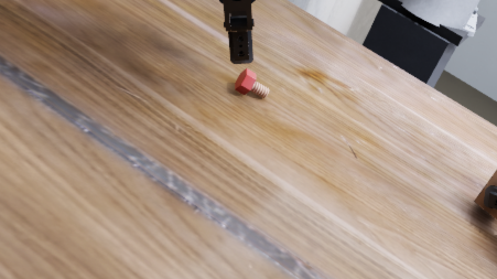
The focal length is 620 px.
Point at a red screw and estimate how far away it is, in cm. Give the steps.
Pixel: (249, 76)
Edge pixels: (238, 77), (266, 94)
Apparent size = √((266 − 238)² + (94 − 77)²) = 33 px
Real size ≈ 3.5 cm
Distance = focal length × real size ÷ apparent size = 620 × 3.5 ÷ 33 = 65.8 cm
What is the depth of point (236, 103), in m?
0.64
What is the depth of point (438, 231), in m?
0.59
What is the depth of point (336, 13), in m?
2.20
